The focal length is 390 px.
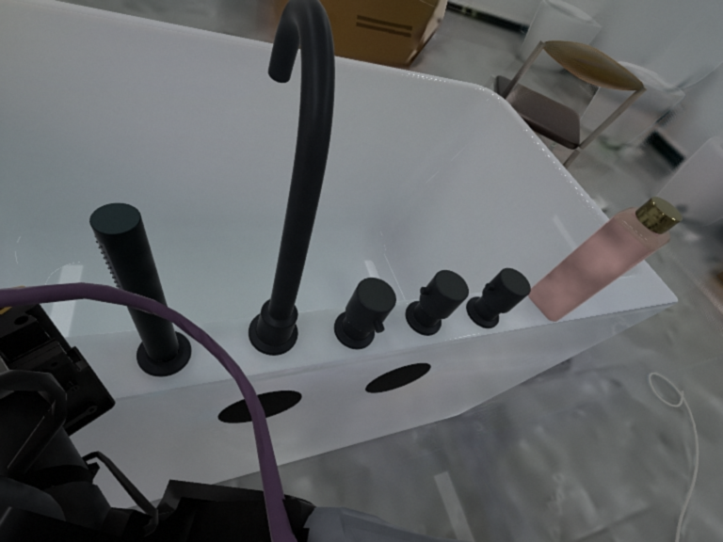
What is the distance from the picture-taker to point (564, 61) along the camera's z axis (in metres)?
1.298

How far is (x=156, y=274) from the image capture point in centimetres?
28.3

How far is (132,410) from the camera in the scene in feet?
1.224

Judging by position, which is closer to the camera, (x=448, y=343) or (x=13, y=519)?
(x=13, y=519)

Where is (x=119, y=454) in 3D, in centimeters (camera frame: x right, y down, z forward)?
(-29.3, 22.1, 46.5)

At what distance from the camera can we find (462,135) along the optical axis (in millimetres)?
1131

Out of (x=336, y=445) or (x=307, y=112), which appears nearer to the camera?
(x=307, y=112)

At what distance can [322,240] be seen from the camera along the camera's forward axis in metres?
1.187

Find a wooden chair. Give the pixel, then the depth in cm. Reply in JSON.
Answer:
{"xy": [528, 103], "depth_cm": 156.5}

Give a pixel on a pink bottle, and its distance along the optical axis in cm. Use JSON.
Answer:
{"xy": [557, 289], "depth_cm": 56.2}

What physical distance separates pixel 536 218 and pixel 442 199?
0.284 metres

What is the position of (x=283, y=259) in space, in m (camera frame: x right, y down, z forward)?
(-0.067, -0.010, 0.334)

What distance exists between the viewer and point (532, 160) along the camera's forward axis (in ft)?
3.227

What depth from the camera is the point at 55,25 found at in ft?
2.238

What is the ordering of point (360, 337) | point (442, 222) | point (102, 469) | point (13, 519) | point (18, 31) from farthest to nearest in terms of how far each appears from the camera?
point (442, 222)
point (18, 31)
point (102, 469)
point (360, 337)
point (13, 519)

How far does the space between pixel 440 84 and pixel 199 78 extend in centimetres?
60.2

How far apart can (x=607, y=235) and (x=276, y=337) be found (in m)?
0.426

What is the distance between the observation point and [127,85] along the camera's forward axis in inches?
30.51

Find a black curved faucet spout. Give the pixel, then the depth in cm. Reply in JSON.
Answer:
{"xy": [312, 135], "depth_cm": 27.3}

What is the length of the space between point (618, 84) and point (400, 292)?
1.008 metres
